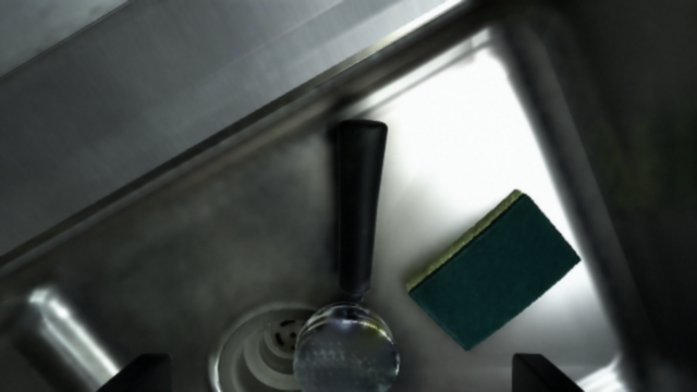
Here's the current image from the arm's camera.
**Which way, and how far, should the hand shift sideways to be centered on pixel (301, 186)? I need it in cm. A rough figure will do. Format: JSON Count right as positive.**
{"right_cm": -3}

**Which way, and how far, should the hand shift sideways to be centered on pixel (272, 84)? I need it in cm. A rough figure will do. Format: JSON Count right as positive.**
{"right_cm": -3}

**Which way, and how far, should the hand shift sideways to be centered on pixel (97, 191)? I need it in cm. A rough figure will do. Format: JSON Count right as positive.**
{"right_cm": -9}

**how far do I still have to push forward to be even with pixel (97, 191)
I need it in cm. A rough figure will do. Format: JSON**
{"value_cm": 4}

**What's the along-axis gap between the gripper tips and pixel (301, 186)? I need it in cm. A rough figure will do. Format: JSON**
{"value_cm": 17}

**What's the range from the camera to pixel (272, 84)? I need it in cm. A rough figure will do. Format: JSON**
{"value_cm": 15}

